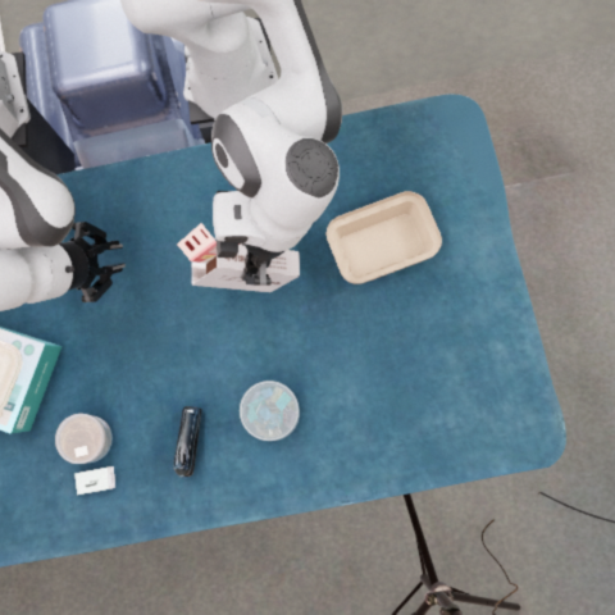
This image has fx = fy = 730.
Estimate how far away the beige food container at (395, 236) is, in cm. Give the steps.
Physical size ≈ 18.7 cm
Edges: (334, 256), (432, 219)
Apparent size = √((432 − 334)² + (256 − 219)²) = 105 px
Distance from the camera = focal length × physical size ÷ apparent size = 730 × 18.7 ÷ 105 = 130.0 cm
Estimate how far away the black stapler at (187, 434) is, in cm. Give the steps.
Physical size ≈ 12.0 cm
Edges: (182, 476), (191, 406)
Apparent size = √((191 − 182)² + (476 − 406)²) = 71 px
Distance from the camera = focal length × physical size ÷ apparent size = 730 × 12.0 ÷ 71 = 123.4 cm
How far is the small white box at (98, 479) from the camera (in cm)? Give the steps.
Physical size ≈ 6.8 cm
Edges: (75, 484), (113, 477)
Apparent size = √((113 − 75)² + (484 − 477)²) = 39 px
Distance from the camera = focal length × physical size ÷ apparent size = 730 × 6.8 ÷ 39 = 127.3 cm
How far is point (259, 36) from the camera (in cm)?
143.9
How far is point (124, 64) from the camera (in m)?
1.44
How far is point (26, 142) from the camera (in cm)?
144.8
